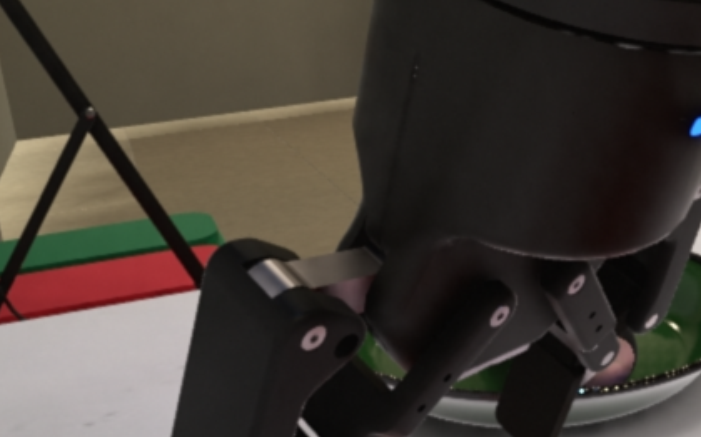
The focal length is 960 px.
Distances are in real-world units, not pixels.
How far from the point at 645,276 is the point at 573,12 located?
14.6 cm

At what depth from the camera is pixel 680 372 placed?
1.291 feet

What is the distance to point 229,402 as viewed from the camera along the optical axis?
0.618ft

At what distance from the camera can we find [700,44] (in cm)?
15.5

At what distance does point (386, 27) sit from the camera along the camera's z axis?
0.597 ft

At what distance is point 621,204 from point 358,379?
7.3 cm

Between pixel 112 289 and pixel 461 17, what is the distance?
0.820 m

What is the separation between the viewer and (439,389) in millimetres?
211

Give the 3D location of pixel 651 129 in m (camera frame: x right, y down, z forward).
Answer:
(0.052, -0.015, 0.167)

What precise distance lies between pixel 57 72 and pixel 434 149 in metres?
0.670

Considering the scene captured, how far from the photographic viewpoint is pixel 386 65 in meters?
0.183

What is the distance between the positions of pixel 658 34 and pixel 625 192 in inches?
1.26

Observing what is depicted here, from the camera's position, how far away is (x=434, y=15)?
0.168m

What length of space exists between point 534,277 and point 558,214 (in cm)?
5.0

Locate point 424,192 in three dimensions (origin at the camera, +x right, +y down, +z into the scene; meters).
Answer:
(0.014, -0.005, 0.183)

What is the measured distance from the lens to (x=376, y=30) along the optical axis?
0.613ft

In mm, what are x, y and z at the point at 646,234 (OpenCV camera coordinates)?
(57, 3, 184)

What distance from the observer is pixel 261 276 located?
18.3 centimetres
